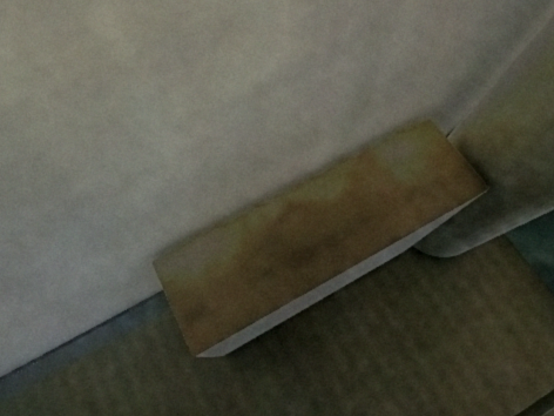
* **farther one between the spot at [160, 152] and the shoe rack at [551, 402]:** the shoe rack at [551, 402]
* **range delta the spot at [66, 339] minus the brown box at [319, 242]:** 0.069 m
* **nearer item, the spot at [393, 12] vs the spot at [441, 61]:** the spot at [393, 12]
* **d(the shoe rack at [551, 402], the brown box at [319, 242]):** 0.257 m
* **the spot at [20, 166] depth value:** 0.145 m
